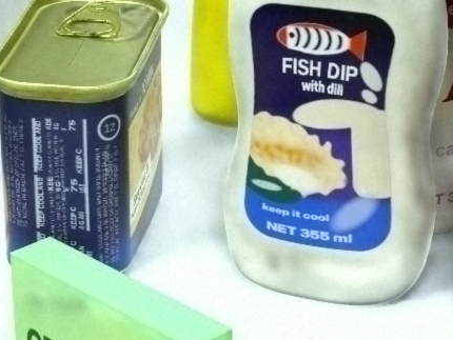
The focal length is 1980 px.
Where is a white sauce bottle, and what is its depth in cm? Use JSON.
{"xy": [345, 158], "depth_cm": 71.3}
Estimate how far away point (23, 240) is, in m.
0.752
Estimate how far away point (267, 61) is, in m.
0.707
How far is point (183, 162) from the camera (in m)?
0.851
